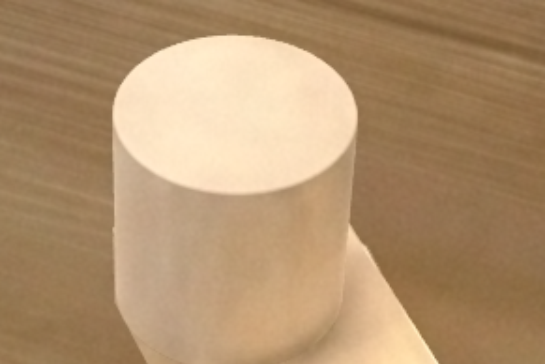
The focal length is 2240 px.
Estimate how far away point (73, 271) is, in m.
0.372
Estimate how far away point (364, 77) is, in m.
0.409
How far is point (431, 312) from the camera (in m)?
0.372
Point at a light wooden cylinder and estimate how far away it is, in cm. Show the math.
Location: (191, 254)
Opposite edges: (114, 203), (350, 203)
Span in pixels = 350 - 114 = 236 px
True span ~ 2.8 cm
Distance from the camera = focal length * true span / span in pixels = 2240 * 2.8 / 236 = 26.6 cm
